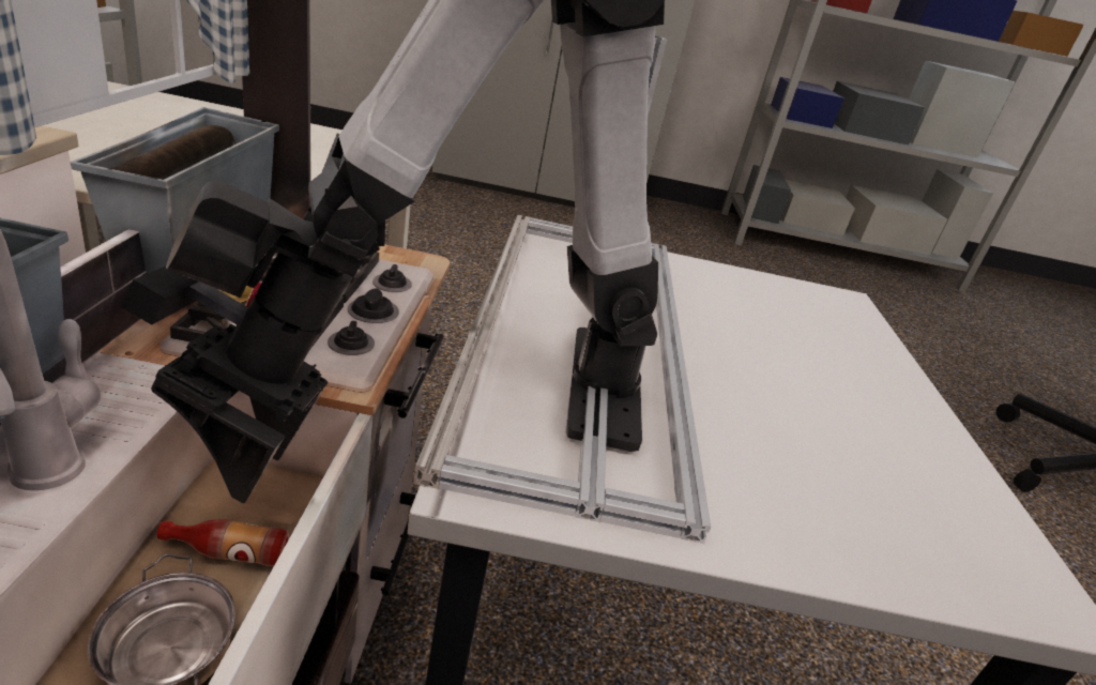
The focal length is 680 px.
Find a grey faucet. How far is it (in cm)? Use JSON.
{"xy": [71, 331], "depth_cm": 52.3}
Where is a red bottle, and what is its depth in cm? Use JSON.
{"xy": [225, 532], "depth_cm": 58.9}
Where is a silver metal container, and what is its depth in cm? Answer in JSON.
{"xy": [149, 637], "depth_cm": 53.3}
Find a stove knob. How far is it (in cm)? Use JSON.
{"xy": [367, 308], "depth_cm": 78.8}
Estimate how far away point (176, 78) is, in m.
0.704
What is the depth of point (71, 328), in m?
0.523
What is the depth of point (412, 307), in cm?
84.2
